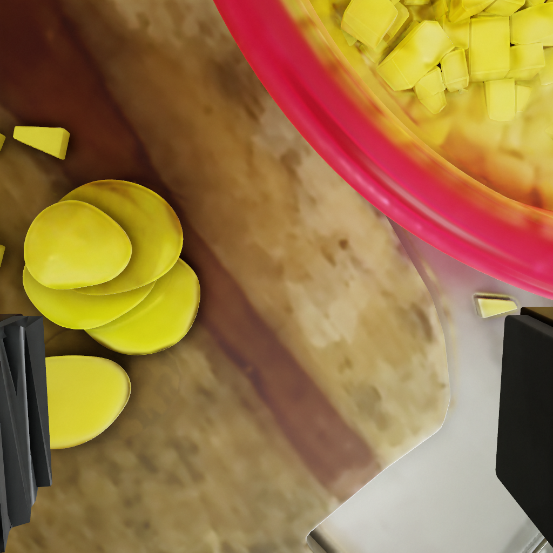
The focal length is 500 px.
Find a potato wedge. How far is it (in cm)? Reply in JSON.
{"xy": [47, 137], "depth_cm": 21.9}
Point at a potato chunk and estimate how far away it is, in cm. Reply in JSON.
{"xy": [491, 308], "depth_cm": 28.4}
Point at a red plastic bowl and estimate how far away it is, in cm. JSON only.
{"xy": [364, 152], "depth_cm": 15.8}
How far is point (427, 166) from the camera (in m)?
0.161
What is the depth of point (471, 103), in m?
0.219
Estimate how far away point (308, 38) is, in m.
0.153
